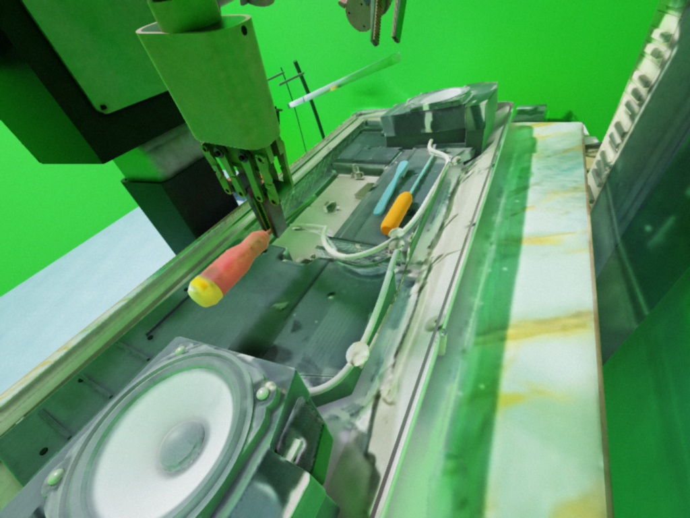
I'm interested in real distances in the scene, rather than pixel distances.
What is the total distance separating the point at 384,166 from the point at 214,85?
1.360 feet

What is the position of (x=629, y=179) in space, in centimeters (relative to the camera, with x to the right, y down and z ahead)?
(56.9, -15.9, 58.4)

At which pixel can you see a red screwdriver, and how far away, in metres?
(201, 286), 0.266 metres

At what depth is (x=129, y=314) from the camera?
1.205 feet

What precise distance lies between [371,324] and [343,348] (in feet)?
0.115

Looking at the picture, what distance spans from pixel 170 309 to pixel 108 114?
0.307m

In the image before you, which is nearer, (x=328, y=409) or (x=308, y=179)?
(x=328, y=409)

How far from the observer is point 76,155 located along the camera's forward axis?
0.433 m

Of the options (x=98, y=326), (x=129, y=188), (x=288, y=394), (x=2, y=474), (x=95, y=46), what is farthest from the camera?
(x=129, y=188)

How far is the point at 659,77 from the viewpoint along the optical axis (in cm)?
53.4

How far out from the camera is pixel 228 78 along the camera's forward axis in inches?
7.87

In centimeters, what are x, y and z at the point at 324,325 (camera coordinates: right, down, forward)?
(-2.1, 6.7, 29.6)

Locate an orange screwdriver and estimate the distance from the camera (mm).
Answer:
(394, 217), 404 mm

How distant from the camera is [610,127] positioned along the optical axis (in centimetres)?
70.9

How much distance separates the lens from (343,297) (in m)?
0.321

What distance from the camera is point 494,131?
0.599 metres

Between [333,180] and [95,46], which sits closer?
[95,46]

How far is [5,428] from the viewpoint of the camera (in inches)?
10.98

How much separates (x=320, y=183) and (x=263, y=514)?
22.17 inches
